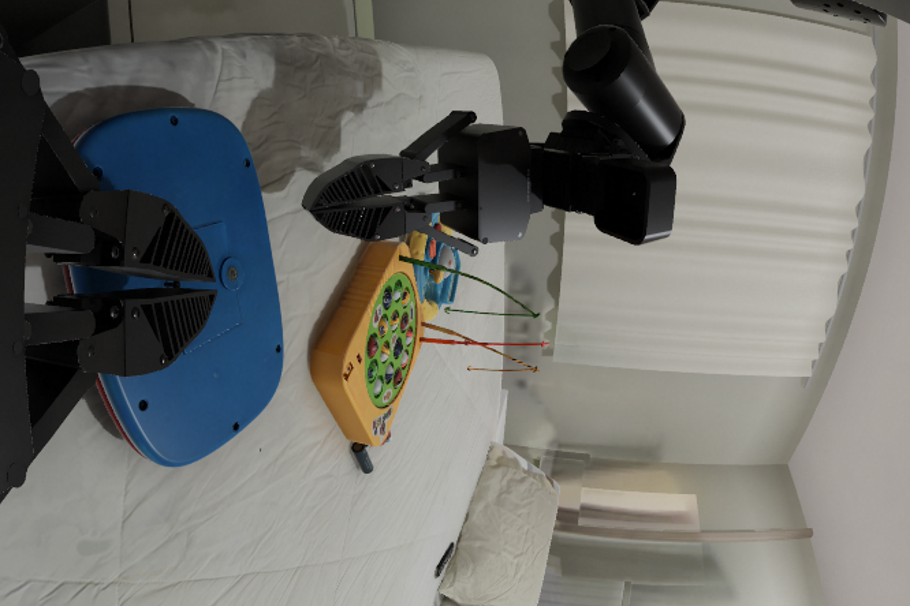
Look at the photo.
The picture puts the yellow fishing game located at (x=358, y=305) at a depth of 39.6 centimeters.
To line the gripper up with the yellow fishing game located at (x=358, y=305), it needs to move 3.5 centimeters to the right.
